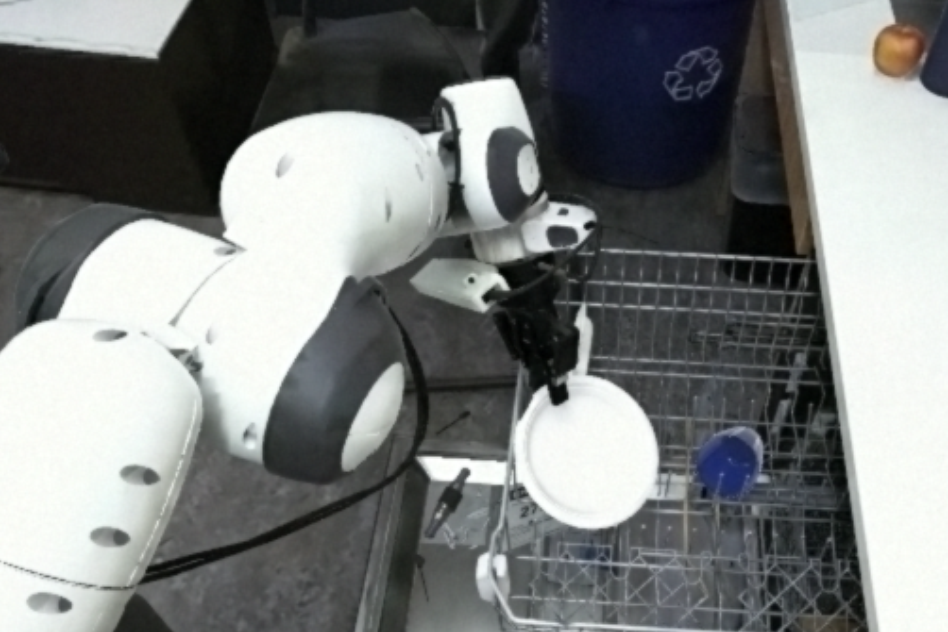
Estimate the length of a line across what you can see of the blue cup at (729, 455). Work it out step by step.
Real size ≈ 8.4 cm
Endpoints: (729, 428), (729, 496)
Apparent size = 496 - 428 = 68 px
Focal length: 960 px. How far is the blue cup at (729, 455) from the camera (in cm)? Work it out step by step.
Depth = focal length · real size / apparent size = 960 · 8.4 / 68 = 118.6 cm
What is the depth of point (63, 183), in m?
2.25
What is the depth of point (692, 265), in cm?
226.1
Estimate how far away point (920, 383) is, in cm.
95.6
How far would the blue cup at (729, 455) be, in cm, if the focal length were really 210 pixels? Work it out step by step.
Depth = focal length · real size / apparent size = 210 · 8.4 / 68 = 25.9 cm
